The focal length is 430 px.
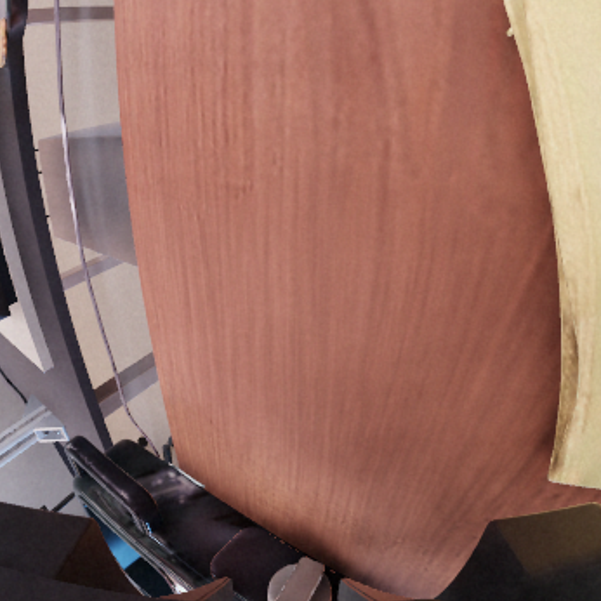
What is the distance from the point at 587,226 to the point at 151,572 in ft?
1.10

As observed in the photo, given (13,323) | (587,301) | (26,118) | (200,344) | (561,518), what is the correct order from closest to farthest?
1. (561,518)
2. (587,301)
3. (200,344)
4. (26,118)
5. (13,323)

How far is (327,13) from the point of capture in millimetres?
77

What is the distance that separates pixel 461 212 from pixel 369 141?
0.02 meters

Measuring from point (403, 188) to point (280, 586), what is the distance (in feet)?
0.50

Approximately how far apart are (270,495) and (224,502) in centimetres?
4.1

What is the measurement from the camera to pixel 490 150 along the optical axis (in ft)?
0.24

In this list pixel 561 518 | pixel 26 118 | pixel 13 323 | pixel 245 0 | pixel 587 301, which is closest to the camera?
pixel 561 518

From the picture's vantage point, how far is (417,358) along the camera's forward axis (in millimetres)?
100

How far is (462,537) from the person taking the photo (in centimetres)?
11.4

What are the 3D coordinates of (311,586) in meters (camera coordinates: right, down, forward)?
(0.005, 0.110, 0.139)

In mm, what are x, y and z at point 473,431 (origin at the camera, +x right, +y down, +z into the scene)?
(44, 32, 98)

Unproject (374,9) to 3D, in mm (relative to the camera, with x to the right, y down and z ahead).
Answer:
(15, -59, 71)

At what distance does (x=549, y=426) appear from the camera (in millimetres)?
85

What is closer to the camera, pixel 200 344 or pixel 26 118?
pixel 200 344

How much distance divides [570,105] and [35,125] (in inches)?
79.09

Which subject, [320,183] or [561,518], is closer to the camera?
[561,518]

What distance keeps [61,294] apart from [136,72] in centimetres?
17.3

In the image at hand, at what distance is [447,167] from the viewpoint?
0.257 ft

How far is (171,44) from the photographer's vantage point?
10.1 cm

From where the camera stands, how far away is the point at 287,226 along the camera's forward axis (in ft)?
0.35

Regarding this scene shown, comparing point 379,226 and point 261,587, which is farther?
point 261,587

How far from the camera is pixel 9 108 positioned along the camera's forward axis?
17.8cm
